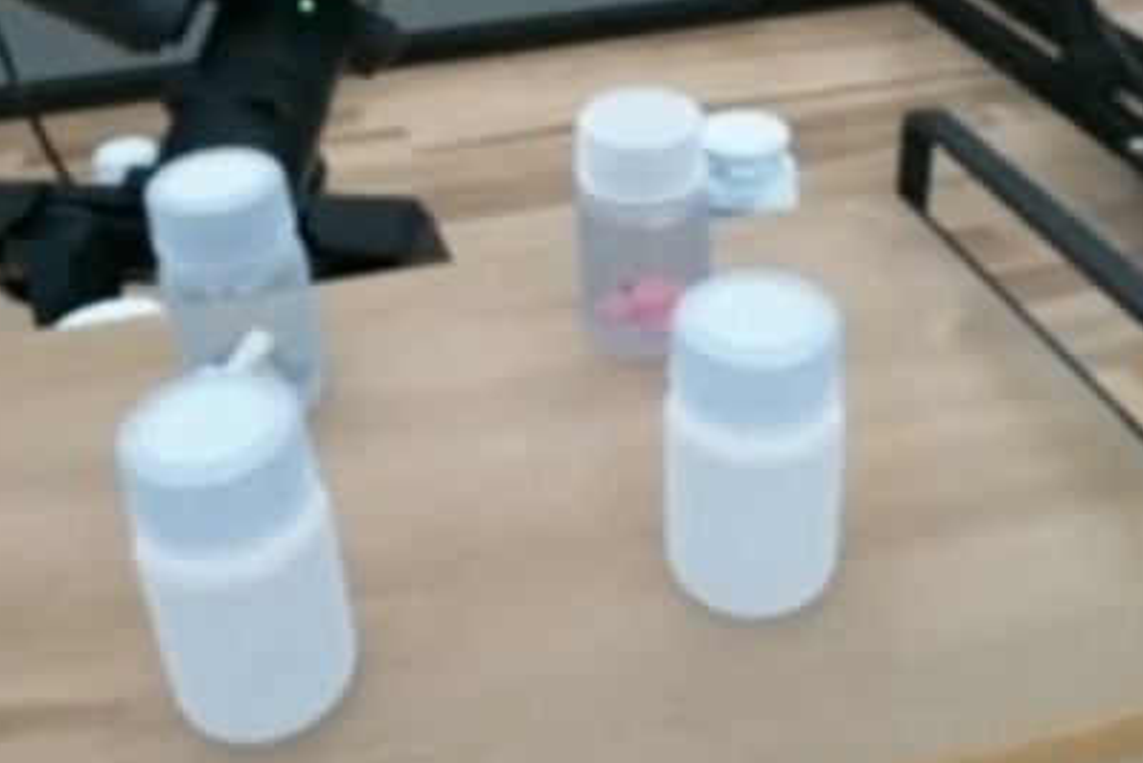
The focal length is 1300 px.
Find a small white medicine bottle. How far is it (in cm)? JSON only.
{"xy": [724, 487], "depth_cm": 23.9}
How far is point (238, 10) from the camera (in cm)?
51.2
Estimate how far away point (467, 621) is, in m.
0.259
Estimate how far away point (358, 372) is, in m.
0.335
